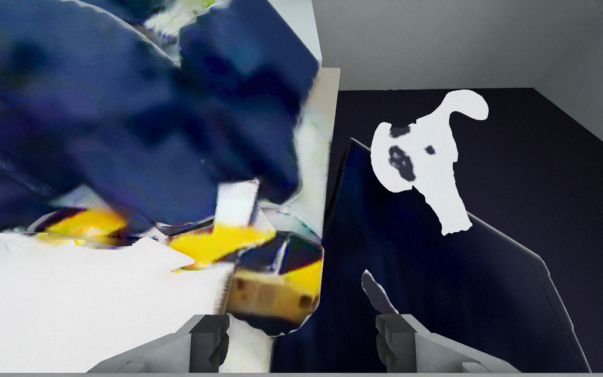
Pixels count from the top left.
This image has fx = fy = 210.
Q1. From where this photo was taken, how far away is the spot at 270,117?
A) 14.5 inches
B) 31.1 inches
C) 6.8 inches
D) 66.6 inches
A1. A

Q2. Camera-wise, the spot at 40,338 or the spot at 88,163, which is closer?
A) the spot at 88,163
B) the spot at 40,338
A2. B

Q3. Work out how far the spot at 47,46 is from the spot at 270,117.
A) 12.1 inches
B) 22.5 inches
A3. A

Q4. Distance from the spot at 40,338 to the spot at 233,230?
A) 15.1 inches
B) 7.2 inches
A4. B

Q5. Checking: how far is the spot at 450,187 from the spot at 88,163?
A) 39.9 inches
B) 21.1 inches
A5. B

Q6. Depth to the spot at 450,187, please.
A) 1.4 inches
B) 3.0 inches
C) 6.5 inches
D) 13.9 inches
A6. D

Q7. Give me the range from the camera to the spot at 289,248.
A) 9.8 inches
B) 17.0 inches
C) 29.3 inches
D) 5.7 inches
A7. A

